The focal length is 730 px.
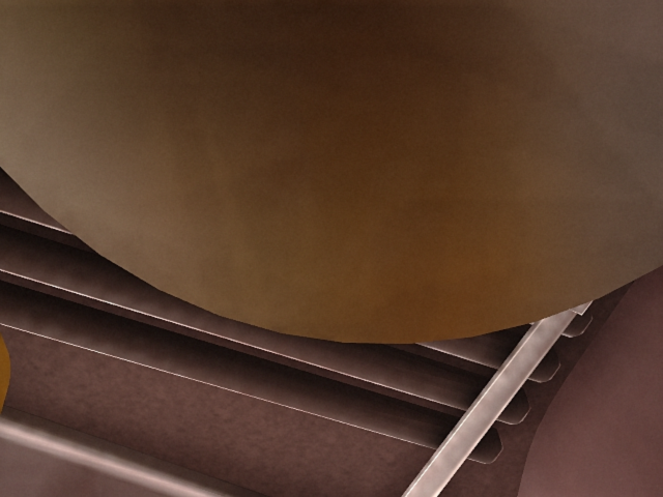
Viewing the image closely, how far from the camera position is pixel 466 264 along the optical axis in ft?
0.272

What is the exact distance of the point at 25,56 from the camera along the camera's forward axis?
7.2 cm

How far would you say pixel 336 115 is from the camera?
0.075 metres

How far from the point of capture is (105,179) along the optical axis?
7.8 cm

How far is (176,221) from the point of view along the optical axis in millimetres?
81

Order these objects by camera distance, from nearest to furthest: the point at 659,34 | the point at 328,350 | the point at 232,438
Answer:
the point at 659,34 < the point at 328,350 < the point at 232,438

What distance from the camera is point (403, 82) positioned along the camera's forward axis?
7.3 centimetres

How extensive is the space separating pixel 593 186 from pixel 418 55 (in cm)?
2.4

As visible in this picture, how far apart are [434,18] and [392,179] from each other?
17mm

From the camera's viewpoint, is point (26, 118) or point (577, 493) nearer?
point (26, 118)

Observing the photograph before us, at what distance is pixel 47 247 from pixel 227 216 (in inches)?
6.12

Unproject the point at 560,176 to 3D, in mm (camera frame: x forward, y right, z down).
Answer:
(78, 24, -8)

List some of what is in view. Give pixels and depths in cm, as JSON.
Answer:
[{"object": "silver wrench", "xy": [517, 371], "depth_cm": 22.7}]

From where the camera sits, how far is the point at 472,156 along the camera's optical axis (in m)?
0.077

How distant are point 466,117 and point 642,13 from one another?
0.019 metres

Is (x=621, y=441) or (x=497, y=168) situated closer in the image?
(x=497, y=168)

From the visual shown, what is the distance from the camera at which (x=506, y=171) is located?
7.7cm

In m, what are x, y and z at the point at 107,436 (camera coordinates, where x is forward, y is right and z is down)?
(0.265, -0.082, 0.068)
